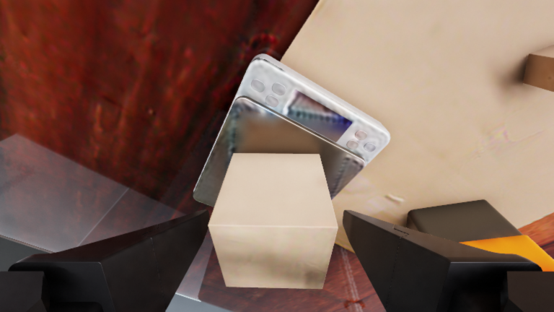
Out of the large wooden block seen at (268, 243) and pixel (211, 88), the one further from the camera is pixel (211, 88).
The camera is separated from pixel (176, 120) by 160 mm.
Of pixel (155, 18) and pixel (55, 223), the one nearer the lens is pixel (155, 18).
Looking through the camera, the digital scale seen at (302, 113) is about 130 mm away.
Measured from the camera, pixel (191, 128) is 164 mm away.
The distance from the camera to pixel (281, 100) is 126 mm.
